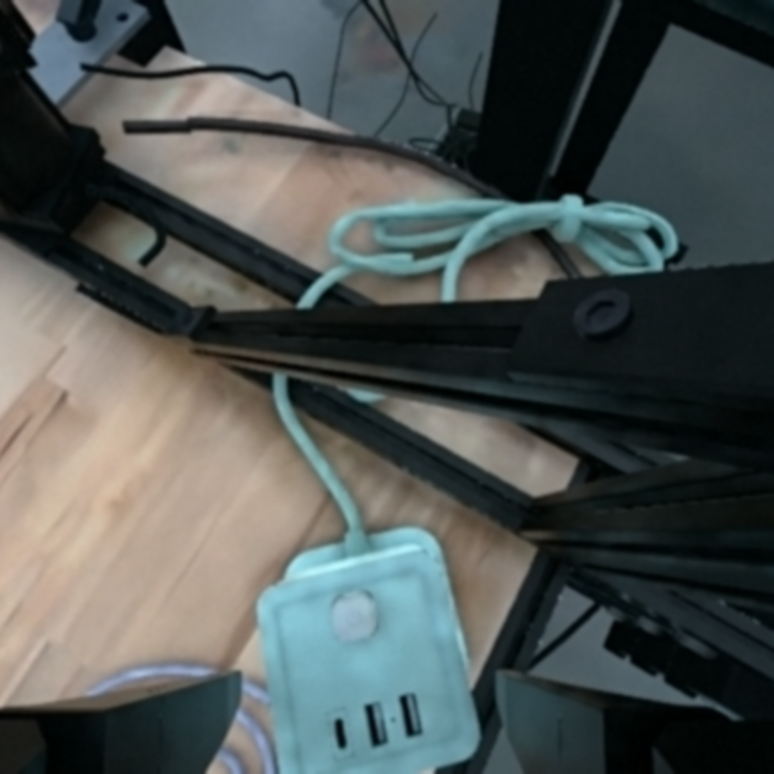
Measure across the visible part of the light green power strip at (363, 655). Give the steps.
Real size ≈ 6.7 cm
Edge pixels: (265, 669), (463, 641)
Size in the image = √((463 − 265)² + (669 − 641)²) = 200 px
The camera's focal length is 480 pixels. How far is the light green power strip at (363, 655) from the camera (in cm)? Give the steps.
Distance from the camera = focal length × real size / size in the image = 480 × 6.7 / 200 = 16.1 cm
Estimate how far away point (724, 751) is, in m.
0.085
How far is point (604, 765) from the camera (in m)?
0.098
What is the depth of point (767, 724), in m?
0.093
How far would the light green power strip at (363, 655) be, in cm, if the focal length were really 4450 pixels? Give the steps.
Distance from the camera = focal length × real size / size in the image = 4450 × 6.7 / 200 = 149.1 cm
